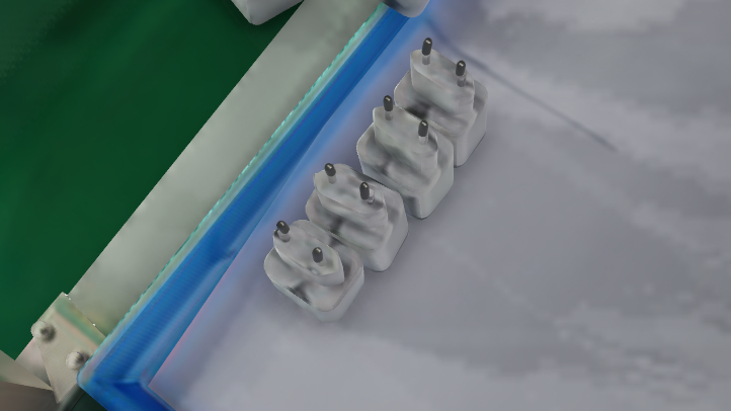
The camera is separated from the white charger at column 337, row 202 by 12.7 in.
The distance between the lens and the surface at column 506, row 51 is 16.2 in.
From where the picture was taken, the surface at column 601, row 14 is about 16.3 in away.
